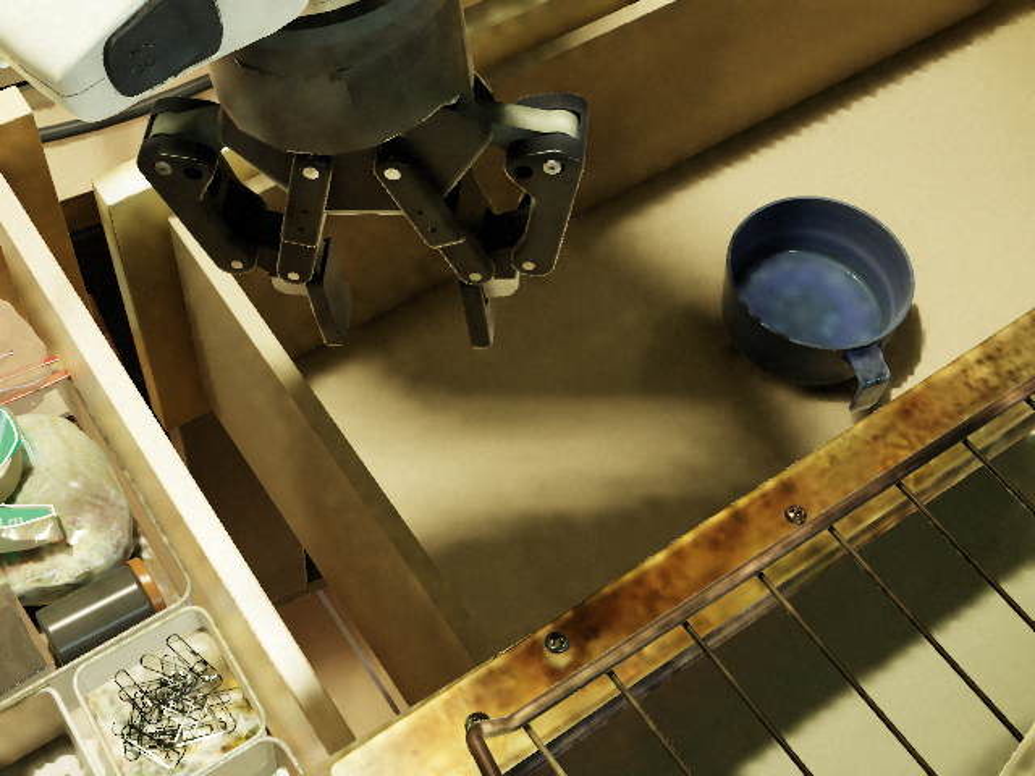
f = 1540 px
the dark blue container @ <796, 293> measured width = 4 inches
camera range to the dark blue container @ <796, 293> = 36 inches
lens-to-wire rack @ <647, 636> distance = 16 inches
